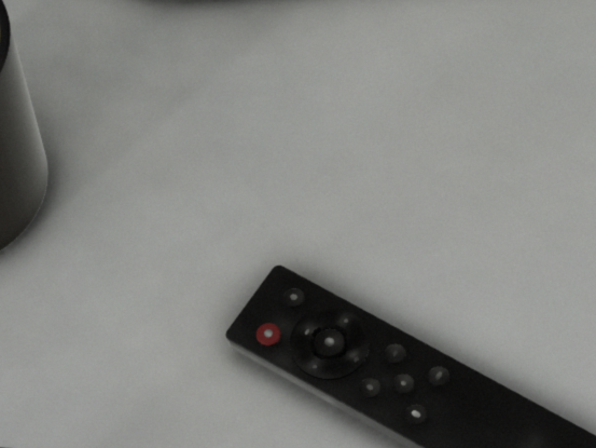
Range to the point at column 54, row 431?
Relative to the camera, the point at column 54, row 431 sits at a depth of 68 centimeters.
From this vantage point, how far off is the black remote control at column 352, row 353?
The range from the camera to the black remote control at column 352, row 353 is 67 centimeters.
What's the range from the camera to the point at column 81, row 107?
The point at column 81, row 107 has a depth from the camera of 76 centimeters.
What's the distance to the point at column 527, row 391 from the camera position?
The estimated depth of the point at column 527, row 391 from the camera is 68 centimeters.
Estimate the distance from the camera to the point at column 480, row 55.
Looking through the camera, the point at column 480, row 55 is about 76 centimeters away.
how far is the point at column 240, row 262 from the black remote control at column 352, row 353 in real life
The segment joining the black remote control at column 352, row 353 and the point at column 240, row 262 has a length of 7 centimeters.
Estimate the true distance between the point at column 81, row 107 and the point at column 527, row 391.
Going straight from the point at column 81, row 107 to the point at column 527, row 391 covers 23 centimeters.
